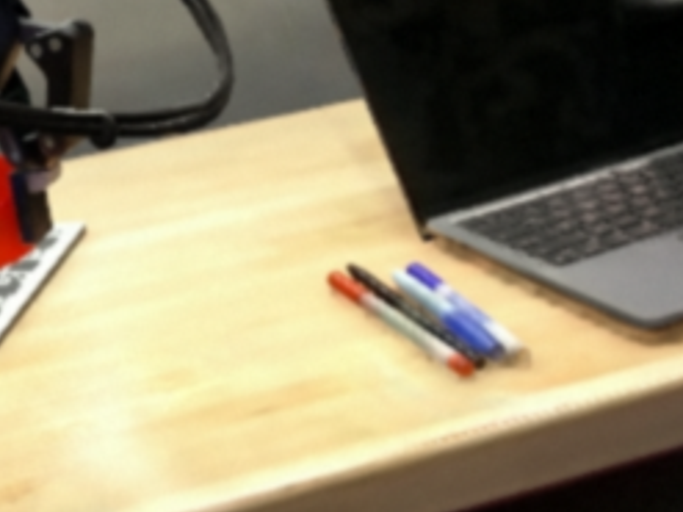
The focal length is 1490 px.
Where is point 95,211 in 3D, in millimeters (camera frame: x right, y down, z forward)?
(-179, -32, 1077)

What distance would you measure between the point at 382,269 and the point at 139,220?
217mm

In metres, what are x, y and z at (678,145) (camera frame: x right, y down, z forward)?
(0.231, -0.076, 1.042)

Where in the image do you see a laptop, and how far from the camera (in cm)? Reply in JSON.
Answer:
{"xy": [568, 51], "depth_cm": 103.9}

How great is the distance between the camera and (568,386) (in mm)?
746

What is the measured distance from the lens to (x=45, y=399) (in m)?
0.785

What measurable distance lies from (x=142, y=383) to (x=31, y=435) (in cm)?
7.2

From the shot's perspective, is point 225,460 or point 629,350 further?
point 629,350

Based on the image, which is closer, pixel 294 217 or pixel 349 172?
pixel 294 217

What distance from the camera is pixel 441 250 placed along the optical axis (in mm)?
938

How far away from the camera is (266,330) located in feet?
2.772

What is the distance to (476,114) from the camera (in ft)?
3.265

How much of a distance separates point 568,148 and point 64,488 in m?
0.464

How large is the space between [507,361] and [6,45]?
0.301 meters

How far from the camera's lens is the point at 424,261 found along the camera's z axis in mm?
923

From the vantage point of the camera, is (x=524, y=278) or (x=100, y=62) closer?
(x=524, y=278)

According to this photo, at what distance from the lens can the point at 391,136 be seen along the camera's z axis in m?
0.966

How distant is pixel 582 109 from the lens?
40.46 inches
